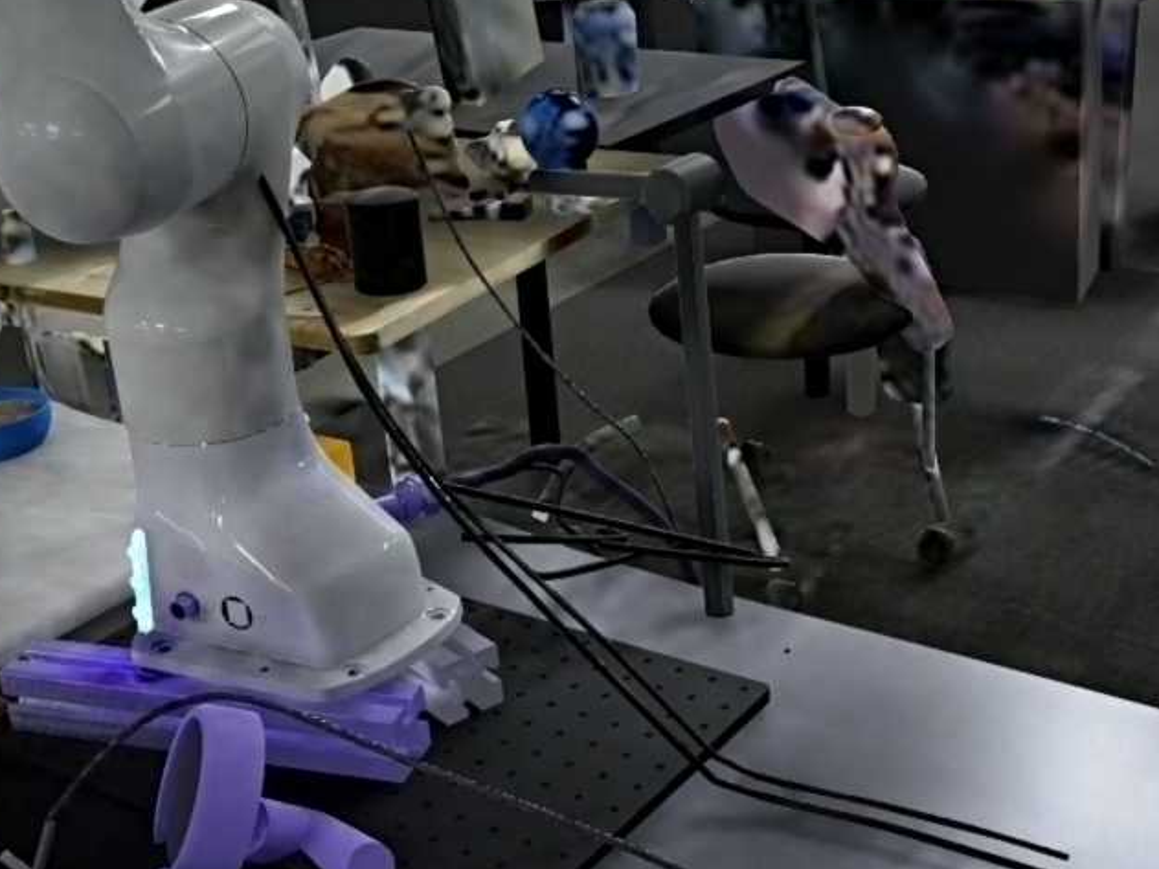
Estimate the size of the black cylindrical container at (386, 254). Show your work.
Actual span ≈ 11.3 cm
Edges: (379, 187), (393, 295)
Span in the image = √((393 − 379)² + (295 − 187)²) = 109 px
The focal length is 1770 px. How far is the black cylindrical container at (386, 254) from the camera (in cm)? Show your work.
Depth = focal length × actual span ÷ span in the image = 1770 × 11.3 ÷ 109 = 183.5 cm
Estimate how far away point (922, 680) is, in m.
1.18
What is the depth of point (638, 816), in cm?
104.6
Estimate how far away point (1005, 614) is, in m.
2.72
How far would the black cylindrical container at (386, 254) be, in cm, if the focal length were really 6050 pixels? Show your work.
Depth = focal length × actual span ÷ span in the image = 6050 × 11.3 ÷ 109 = 627.2 cm
